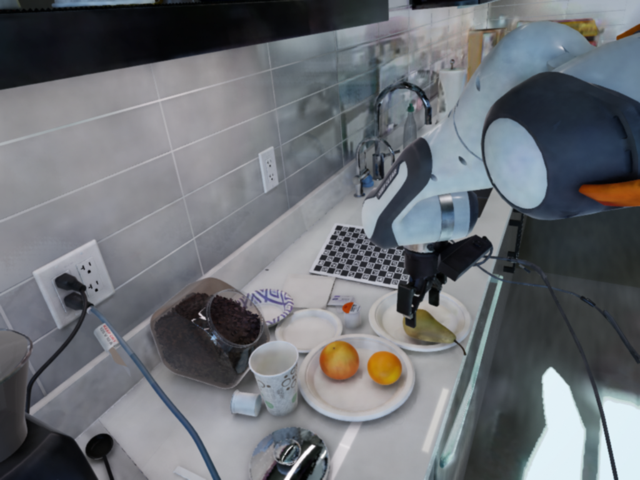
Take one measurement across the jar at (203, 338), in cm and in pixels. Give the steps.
Actual size: about 21.5 cm
Edges: (177, 374), (239, 289)
Size in pixels = sqrt((239 - 177)^2 + (374 - 289)^2) = 105 px
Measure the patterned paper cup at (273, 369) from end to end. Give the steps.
Actual size: about 13.1 cm
Edges: (273, 340), (273, 414)
Size in pixels = 414 - 340 = 74 px
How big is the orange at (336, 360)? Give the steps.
Actual size: about 7.7 cm
Edges: (319, 360), (359, 360)
Size in pixels = 359 - 319 = 40 px
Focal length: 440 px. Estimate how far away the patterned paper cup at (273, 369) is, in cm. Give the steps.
Depth = focal length * actual size / size in pixels = 440 * 13.1 / 74 = 77.9 cm
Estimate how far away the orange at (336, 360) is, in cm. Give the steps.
Depth = focal length * actual size / size in pixels = 440 * 7.7 / 40 = 84.7 cm
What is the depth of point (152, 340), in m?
0.916
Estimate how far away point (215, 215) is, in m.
1.060
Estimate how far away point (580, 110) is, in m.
0.263
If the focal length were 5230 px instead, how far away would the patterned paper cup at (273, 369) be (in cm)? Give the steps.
Depth = focal length * actual size / size in pixels = 5230 * 13.1 / 74 = 925.9 cm
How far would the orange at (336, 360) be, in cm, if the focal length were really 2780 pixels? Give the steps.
Depth = focal length * actual size / size in pixels = 2780 * 7.7 / 40 = 535.1 cm
